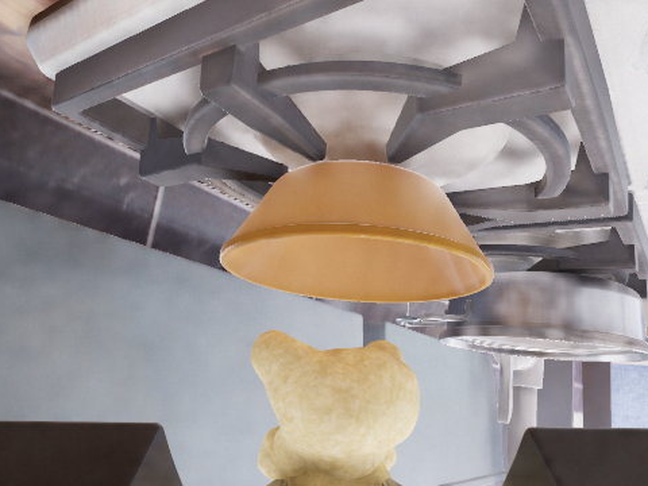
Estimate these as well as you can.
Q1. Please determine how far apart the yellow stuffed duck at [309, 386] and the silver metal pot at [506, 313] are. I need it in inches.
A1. 4.7 in

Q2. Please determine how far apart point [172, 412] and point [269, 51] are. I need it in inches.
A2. 5.5 in

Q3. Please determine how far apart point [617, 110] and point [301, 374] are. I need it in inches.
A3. 4.3 in

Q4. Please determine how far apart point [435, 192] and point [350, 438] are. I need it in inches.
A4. 2.7 in

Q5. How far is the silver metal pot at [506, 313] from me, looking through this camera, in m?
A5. 0.215 m

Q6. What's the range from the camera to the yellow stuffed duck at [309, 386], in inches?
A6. 5.0 in

